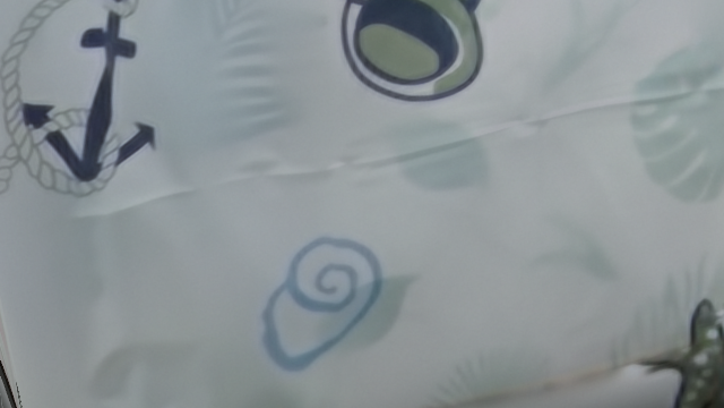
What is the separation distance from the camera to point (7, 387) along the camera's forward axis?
2308 mm
